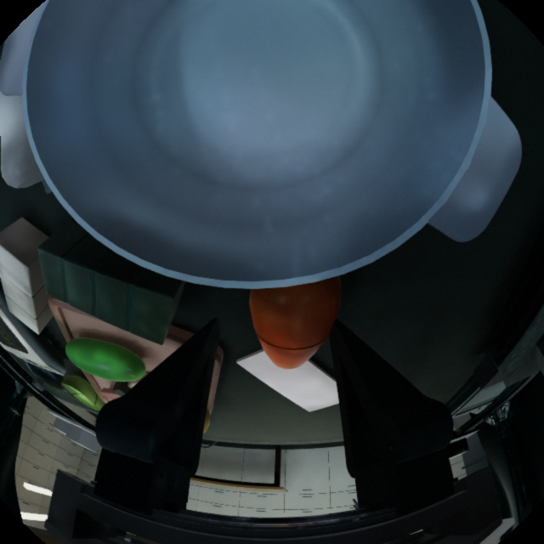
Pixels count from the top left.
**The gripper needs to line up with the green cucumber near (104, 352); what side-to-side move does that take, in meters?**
Estimate: 0.125 m left.

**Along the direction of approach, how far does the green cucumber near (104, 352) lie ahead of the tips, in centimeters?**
About 0.5 cm, forward only.

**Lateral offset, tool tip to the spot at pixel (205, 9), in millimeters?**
27 mm left or so.

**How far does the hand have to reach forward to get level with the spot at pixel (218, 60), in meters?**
0.023 m ahead.

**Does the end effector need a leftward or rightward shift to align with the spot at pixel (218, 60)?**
Going by the photo, left.

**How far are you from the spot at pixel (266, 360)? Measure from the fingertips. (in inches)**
Estimated at 2.5 in.

